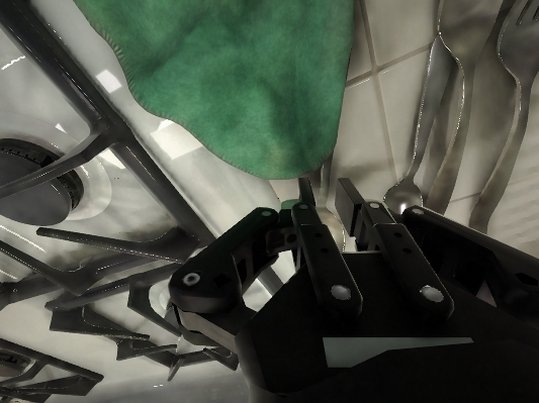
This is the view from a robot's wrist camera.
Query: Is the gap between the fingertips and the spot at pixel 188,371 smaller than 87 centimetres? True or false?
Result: true
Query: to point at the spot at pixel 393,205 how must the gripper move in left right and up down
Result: 5.5 centimetres right, 1.6 centimetres down
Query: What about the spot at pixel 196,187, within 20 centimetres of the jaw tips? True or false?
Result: true
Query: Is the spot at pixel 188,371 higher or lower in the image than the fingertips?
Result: lower
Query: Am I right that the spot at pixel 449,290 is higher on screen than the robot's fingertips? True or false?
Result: false
